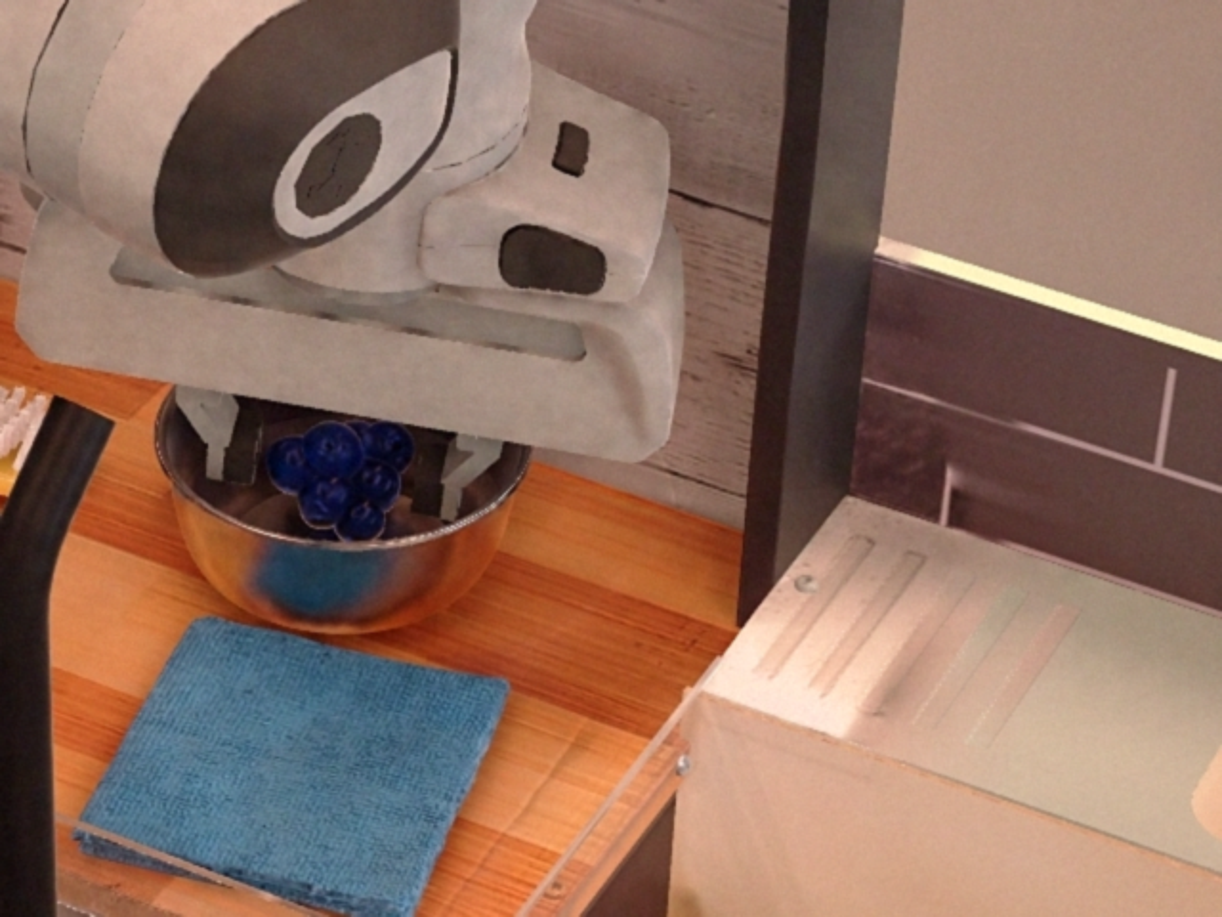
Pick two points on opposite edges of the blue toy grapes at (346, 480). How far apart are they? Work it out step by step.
Physical size ~ 4.1 cm
Endpoints: (271, 480), (400, 480)
Size in the image = 400 - 271 = 129 px
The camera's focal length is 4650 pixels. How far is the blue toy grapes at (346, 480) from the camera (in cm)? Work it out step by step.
Distance = focal length * physical size / size in the image = 4650 * 4.1 / 129 = 147.8 cm
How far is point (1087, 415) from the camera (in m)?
1.407
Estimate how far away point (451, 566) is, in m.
1.410
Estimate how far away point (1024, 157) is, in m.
2.033
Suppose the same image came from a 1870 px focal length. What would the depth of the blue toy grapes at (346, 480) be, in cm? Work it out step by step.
Distance = focal length * physical size / size in the image = 1870 * 4.1 / 129 = 59.4 cm
